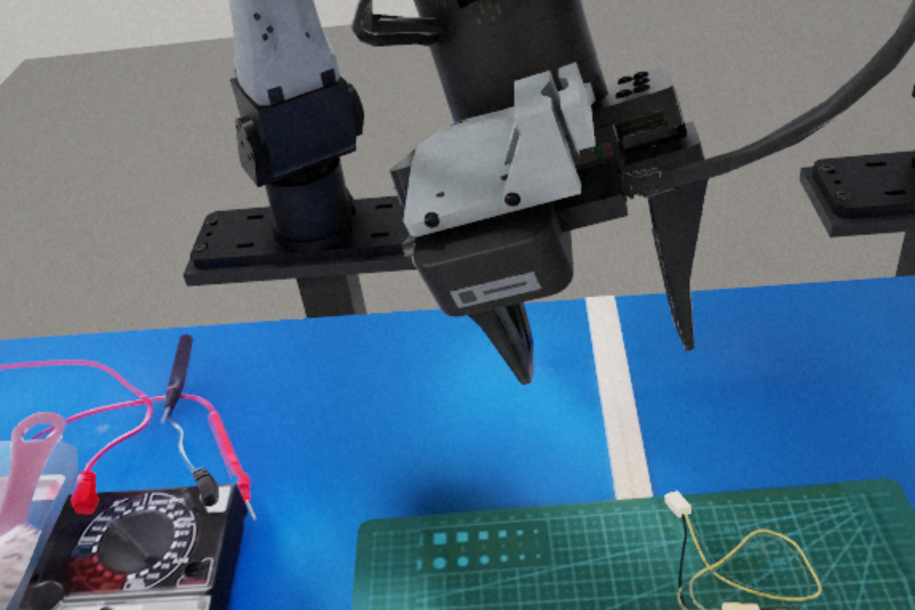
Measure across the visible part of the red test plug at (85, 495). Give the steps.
Physical span ≈ 2.4 cm
Edge pixels: (85, 471), (85, 513)
Span in pixels = 513 - 471 = 42 px
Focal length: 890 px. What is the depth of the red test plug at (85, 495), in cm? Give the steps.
Depth = focal length × physical span / span in pixels = 890 × 2.4 / 42 = 50.9 cm
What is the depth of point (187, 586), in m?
0.467
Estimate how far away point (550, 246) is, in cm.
24.5
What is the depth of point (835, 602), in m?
0.439
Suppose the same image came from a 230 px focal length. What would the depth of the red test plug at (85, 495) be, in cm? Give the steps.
Depth = focal length × physical span / span in pixels = 230 × 2.4 / 42 = 13.1 cm
